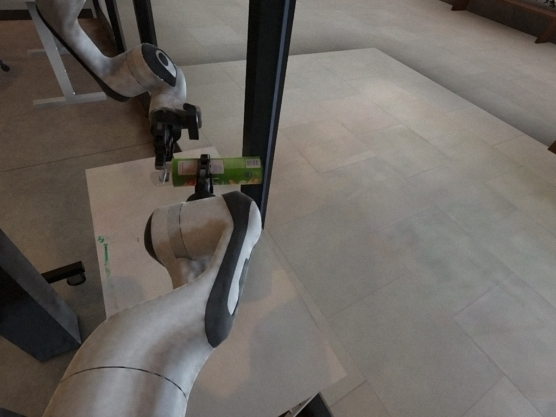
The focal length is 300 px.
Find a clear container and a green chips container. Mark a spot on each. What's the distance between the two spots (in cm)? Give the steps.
Clear container: at (157, 177), depth ≈ 68.8 cm
Green chips container: at (221, 166), depth ≈ 69.6 cm
Gap in the image plane ≈ 14.8 cm
Depth gap = 69.6 - 68.8 = 0.8 cm
Total distance = √(gap in the image plane² + depth gap²) = √(14.8² + 0.8²) = 14.8 cm
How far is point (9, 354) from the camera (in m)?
1.185
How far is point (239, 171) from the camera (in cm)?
70.4
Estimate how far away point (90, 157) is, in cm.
200.2
